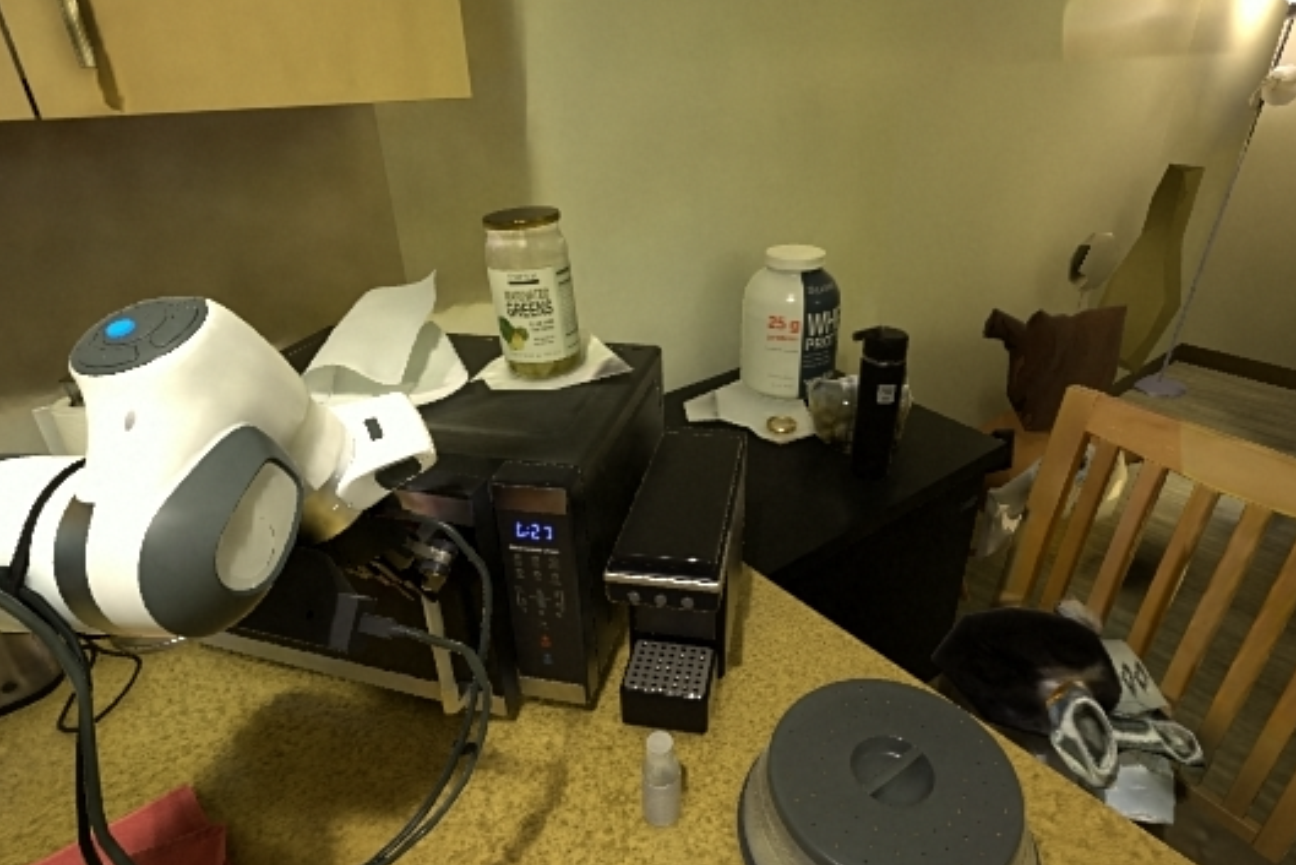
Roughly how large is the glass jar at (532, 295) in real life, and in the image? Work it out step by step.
Actual span: about 18.7 cm
Edge pixels: (520, 208), (544, 377)
Span in pixels = sqrt((544 - 520)^2 + (377 - 208)^2) = 171 px
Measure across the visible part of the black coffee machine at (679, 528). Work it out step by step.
Actual span: about 25.8 cm
Edge pixels: (661, 641), (695, 429)
Span in pixels = sqrt((695 - 661)^2 + (641 - 429)^2) = 215 px
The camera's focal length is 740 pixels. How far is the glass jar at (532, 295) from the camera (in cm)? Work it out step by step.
Distance = focal length * actual span / span in pixels = 740 * 18.7 / 171 = 80.9 cm
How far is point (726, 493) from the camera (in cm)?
79.6
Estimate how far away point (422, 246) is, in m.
1.18
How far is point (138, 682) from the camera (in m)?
0.86
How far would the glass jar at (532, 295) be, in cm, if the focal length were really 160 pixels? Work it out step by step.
Distance = focal length * actual span / span in pixels = 160 * 18.7 / 171 = 17.5 cm
